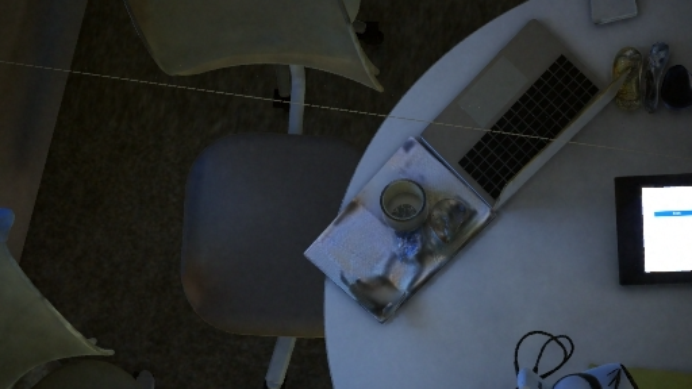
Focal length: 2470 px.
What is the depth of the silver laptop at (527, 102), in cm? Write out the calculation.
Real span ≈ 32.0 cm
Edge pixels: (455, 175), (574, 56)
Span in the image = sqrt((574 - 455)^2 + (175 - 56)^2) = 168 px
Distance from the camera = focal length * real span / span in the image = 2470 * 32.0 / 168 = 470.5 cm
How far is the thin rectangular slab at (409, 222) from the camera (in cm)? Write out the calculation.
Real span ≈ 29.7 cm
Edge pixels: (346, 292), (453, 175)
Span in the image = sqrt((453 - 346)^2 + (292 - 175)^2) = 159 px
Distance from the camera = focal length * real span / span in the image = 2470 * 29.7 / 159 = 461.4 cm
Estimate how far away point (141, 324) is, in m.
5.271
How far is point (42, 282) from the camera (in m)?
5.330
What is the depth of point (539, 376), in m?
4.249
